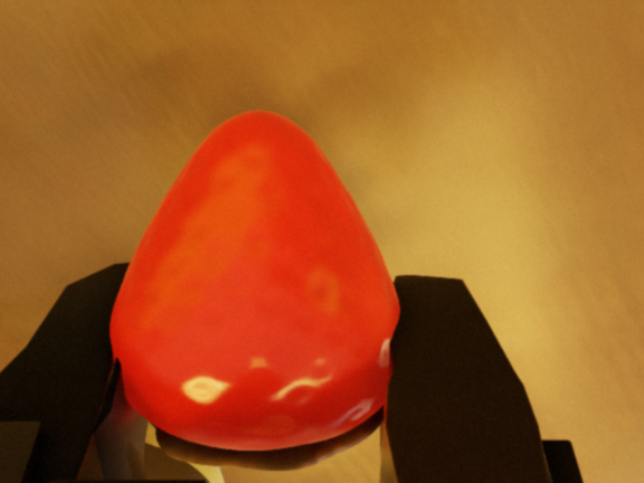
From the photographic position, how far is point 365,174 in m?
0.147

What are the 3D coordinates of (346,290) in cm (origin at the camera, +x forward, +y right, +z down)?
(10.4, 0.3, 0.6)

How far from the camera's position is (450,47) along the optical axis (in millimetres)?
132

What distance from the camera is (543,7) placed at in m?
0.128

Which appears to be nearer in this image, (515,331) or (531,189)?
(531,189)

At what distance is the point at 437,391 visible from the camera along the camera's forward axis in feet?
0.325

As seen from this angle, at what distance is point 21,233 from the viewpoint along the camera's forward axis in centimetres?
15.4

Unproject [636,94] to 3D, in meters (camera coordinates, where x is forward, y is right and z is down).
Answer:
(0.138, 0.052, -0.024)

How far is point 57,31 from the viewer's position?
0.130m

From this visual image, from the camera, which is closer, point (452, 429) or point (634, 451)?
point (452, 429)

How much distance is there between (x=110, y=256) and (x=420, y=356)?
0.075 m

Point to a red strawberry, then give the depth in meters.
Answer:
[196, 332], 0.100 meters

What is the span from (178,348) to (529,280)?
8.5cm

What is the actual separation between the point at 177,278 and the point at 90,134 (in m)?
0.050

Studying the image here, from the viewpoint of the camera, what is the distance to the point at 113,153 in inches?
5.66

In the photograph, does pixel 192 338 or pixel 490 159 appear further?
pixel 490 159

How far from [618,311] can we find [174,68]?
9.9 cm

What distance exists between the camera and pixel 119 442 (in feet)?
0.345
